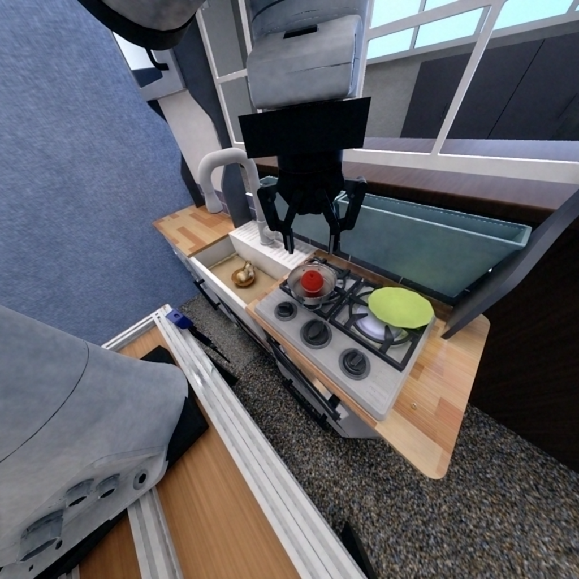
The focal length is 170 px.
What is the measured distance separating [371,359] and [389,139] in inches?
33.18

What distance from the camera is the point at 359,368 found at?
0.26m

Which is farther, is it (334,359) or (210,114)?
(210,114)

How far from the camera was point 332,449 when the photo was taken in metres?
0.60

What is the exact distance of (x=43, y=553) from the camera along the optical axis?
6.77 inches

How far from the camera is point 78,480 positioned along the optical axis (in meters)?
0.16

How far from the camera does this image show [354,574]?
155 mm

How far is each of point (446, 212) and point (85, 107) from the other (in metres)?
1.02

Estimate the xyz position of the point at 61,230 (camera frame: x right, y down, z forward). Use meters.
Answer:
(-0.820, -0.211, 0.614)

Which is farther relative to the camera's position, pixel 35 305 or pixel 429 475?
pixel 35 305

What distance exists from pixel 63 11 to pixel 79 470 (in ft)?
3.36

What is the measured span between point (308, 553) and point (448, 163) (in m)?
0.47

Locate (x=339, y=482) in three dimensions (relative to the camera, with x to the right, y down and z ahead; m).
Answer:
(0.162, 0.626, 0.552)

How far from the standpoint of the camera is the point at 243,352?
872 millimetres

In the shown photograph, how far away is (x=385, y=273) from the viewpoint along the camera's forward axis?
0.40m

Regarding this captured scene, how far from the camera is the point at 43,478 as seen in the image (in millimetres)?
142

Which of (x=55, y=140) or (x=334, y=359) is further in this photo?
(x=55, y=140)
